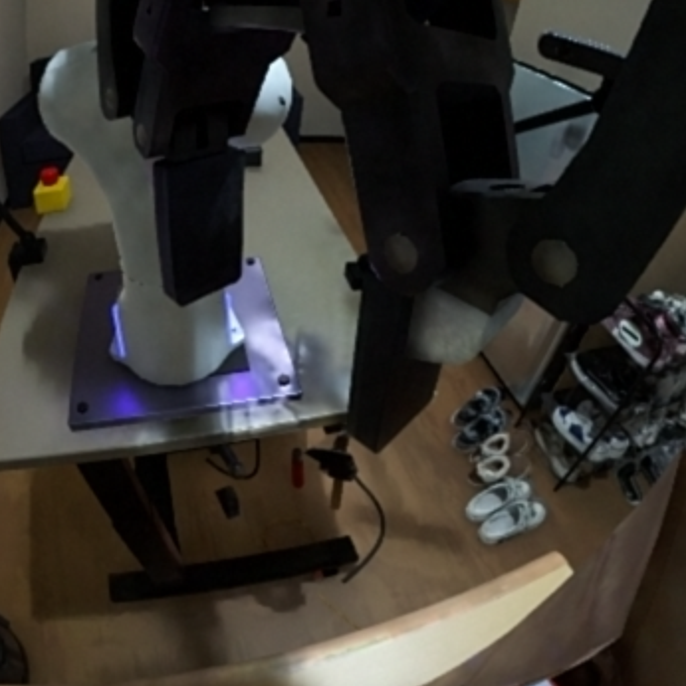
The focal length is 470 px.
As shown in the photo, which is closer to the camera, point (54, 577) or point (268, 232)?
point (268, 232)

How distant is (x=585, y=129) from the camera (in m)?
1.146

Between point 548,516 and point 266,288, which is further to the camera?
point 548,516

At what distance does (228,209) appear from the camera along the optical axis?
0.369 feet

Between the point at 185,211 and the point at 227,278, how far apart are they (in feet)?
0.086

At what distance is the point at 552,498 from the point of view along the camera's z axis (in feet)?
4.627

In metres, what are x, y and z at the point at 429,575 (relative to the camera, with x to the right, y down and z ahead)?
(0.227, 0.659, 1.195)

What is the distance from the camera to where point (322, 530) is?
4.187 feet

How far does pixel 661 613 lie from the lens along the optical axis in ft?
0.533

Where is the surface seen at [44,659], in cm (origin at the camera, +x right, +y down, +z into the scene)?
(-79.9, 80.9, 85.5)

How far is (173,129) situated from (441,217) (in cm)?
7.0

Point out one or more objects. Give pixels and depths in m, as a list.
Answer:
- shoe rack (550,405): 1.498 m

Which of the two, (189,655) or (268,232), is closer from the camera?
(268,232)

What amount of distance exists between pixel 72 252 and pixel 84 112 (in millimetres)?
511

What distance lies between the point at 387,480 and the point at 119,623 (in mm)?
905

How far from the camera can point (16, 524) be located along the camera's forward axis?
111.0 centimetres

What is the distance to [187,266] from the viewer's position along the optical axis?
112mm

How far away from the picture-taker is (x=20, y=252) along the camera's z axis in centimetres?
70.4
